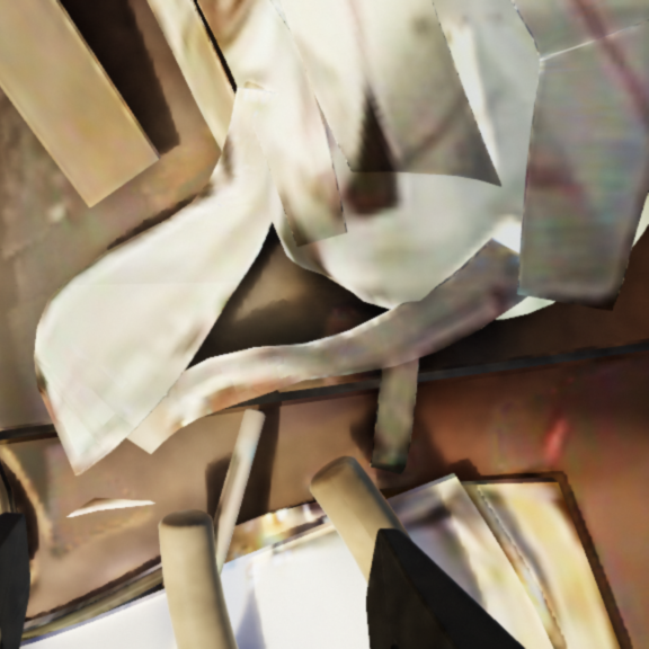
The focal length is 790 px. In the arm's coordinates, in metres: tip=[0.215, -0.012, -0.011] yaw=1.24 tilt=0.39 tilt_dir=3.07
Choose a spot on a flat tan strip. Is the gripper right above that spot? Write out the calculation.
Flat tan strip: pixel (71, 77)
Spot straight below the gripper: (239, 435)
Offset right in the image ~ -0.039 m
Offset up in the image ~ 0.076 m
Image right, in the arm's axes = (cos(yaw), sin(yaw)) = (cos(1.24), sin(1.24)) = (0.325, 0.946)
Image up, in the arm's axes = (-sin(yaw), cos(yaw)) = (-0.946, 0.325)
Move = offset right * image right + offset up * image up = -0.039 * (0.325, 0.946) + 0.076 * (-0.946, 0.325) = (-0.085, -0.012) m
Target = tip + move = (0.215, -0.012) + (-0.085, -0.012) = (0.130, -0.024) m
Length of the move = sqrt((-0.085)**2 + (-0.012)**2) = 0.086 m
Lined up (within 0.02 m)? 0.086 >= 0.02, so no
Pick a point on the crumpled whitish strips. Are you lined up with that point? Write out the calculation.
Crumpled whitish strips: pixel (455, 177)
Spot straight below the gripper: (239, 435)
Offset right in the image ~ 0.041 m
Offset up in the image ~ 0.059 m
Image right, in the arm's axes = (cos(yaw), sin(yaw)) = (cos(1.24), sin(1.24)) = (0.325, 0.946)
Image up, in the arm's axes = (-sin(yaw), cos(yaw)) = (-0.946, 0.325)
Move = offset right * image right + offset up * image up = 0.041 * (0.325, 0.946) + 0.059 * (-0.946, 0.325) = (-0.042, 0.058) m
Target = tip + move = (0.215, -0.012) + (-0.042, 0.058) = (0.173, 0.046) m
Length of the move = sqrt((-0.042)**2 + 0.058**2) = 0.072 m
Lined up (within 0.02 m)? 0.072 >= 0.02, so no
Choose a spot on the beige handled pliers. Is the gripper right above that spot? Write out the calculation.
Beige handled pliers: pixel (207, 622)
Spot straight below the gripper: (239, 435)
Offset right in the image ~ -0.004 m
Offset up in the image ~ -0.036 m
Image right, in the arm's axes = (cos(yaw), sin(yaw)) = (cos(1.24), sin(1.24)) = (0.325, 0.946)
Image up, in the arm's axes = (-sin(yaw), cos(yaw)) = (-0.946, 0.325)
Move = offset right * image right + offset up * image up = -0.004 * (0.325, 0.946) + (-0.036) * (-0.946, 0.325) = (0.033, -0.015) m
Target = tip + move = (0.215, -0.012) + (0.033, -0.015) = (0.248, -0.027) m
Length of the move = sqrt(0.033**2 + (-0.015)**2) = 0.036 m
Lined up (within 0.02 m)? 0.036 >= 0.02, so no
